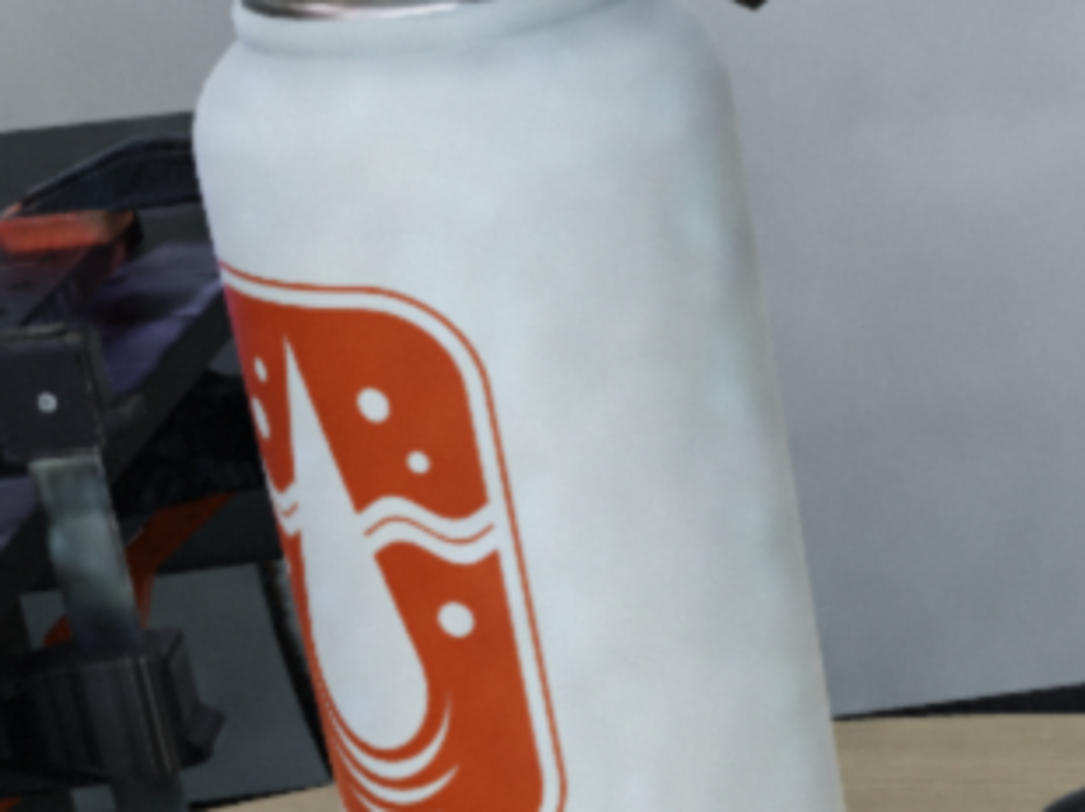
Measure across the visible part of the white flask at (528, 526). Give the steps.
True span ≈ 8.8 cm
Opposite edges: (287, 575), (790, 474)
Span in the image = √((790 - 287)² + (575 - 474)²) = 513 px
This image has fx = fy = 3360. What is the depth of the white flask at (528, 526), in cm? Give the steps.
Distance from the camera = focal length · true span / span in the image = 3360 · 8.8 / 513 = 57.6 cm
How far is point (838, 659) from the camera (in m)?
2.37
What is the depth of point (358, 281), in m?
0.53
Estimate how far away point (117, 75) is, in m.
2.18
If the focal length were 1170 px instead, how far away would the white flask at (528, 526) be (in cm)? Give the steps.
Distance from the camera = focal length · true span / span in the image = 1170 · 8.8 / 513 = 20.1 cm
